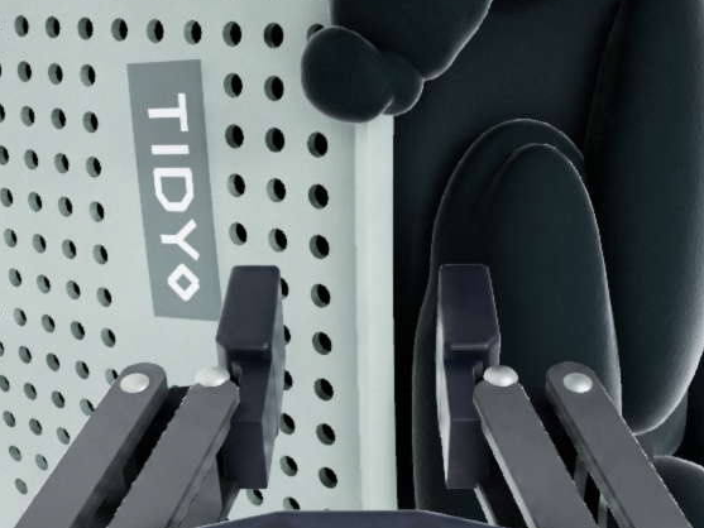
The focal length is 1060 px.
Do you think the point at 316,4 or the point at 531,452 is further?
the point at 316,4

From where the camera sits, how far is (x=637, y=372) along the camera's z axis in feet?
0.679

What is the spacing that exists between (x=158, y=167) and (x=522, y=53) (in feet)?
0.274

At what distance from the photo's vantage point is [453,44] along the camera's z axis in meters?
0.176

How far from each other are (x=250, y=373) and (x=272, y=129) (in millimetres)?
82

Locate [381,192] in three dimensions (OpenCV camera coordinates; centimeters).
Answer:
(0.5, -1.3, 20.0)

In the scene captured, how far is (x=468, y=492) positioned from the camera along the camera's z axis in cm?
20.4

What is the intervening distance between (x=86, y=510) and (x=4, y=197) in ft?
0.526

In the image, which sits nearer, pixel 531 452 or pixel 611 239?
pixel 531 452

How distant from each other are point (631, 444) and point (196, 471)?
5.4 cm

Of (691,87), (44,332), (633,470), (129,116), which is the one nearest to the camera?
(633,470)

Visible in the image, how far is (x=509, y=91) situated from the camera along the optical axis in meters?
0.204

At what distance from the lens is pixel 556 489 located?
0.126m

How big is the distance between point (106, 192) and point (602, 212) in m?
0.114

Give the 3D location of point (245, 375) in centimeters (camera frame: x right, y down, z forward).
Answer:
(-1.4, 1.5, 14.6)

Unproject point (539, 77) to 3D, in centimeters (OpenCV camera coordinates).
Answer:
(3.6, -3.6, 20.3)

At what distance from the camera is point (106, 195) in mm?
246

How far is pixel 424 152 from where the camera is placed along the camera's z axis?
206 millimetres

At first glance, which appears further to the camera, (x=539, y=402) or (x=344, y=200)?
(x=344, y=200)

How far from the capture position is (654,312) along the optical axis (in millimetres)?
201

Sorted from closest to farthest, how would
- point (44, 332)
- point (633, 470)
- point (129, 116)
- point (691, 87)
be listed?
point (633, 470) < point (691, 87) < point (129, 116) < point (44, 332)

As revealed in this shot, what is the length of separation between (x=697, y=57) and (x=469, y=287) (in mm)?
73

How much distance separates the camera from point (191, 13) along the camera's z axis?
221mm
